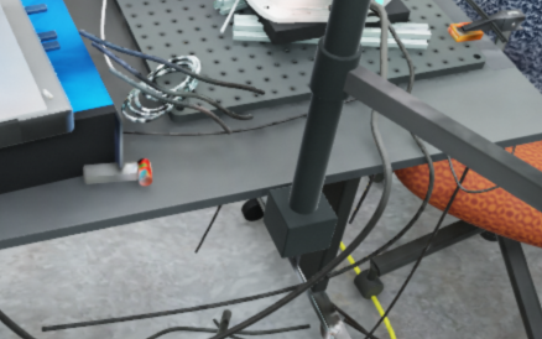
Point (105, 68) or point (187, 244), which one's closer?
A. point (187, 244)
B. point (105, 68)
B. point (105, 68)
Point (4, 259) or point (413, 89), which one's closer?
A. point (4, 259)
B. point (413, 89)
B. point (413, 89)
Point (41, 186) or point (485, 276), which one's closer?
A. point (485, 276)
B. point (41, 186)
B. point (41, 186)
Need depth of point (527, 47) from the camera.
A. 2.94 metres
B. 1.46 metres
B. 1.46 metres
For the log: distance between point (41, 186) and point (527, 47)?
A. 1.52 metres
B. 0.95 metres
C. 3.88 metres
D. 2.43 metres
B. 0.95 metres
